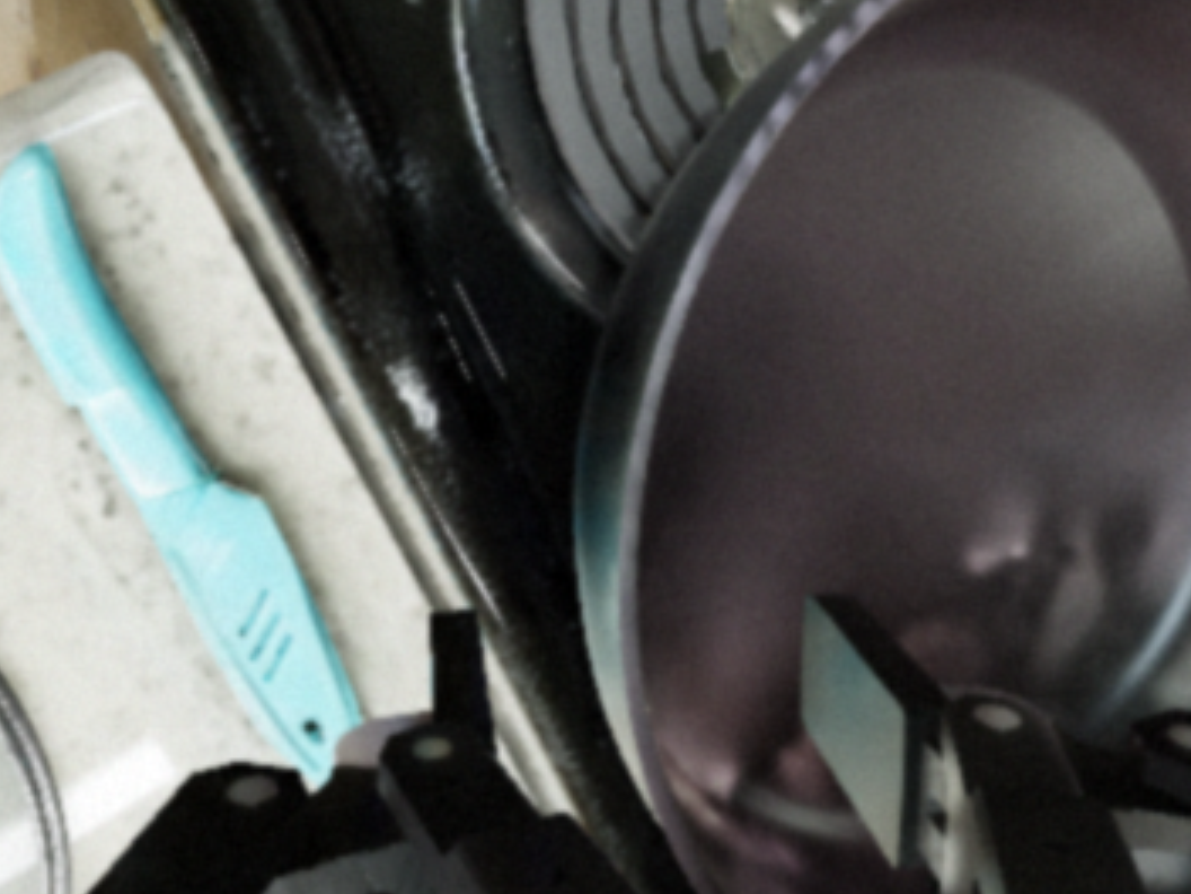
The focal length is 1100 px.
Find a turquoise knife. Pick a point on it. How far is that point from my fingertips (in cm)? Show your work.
Where the fingertips would meet: pixel (639, 656), depth ≈ 17.0 cm
Turquoise knife: pixel (38, 296), depth ≈ 26.3 cm
Forward = object depth - fingertip depth = 26.3 - 17.0 = 9.3 cm
Right of the fingertips ≈ -13.3 cm
Down from the fingertips ≈ -6.4 cm
Straight-line distance = sqrt(forward^2 + right^2 + down^2) = sqrt(9.3^2 + (-13.3)^2 + (-6.4)^2) = 17.4 cm
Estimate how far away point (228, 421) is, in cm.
29.9
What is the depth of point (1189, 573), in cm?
35.6
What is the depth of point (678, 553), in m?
0.284
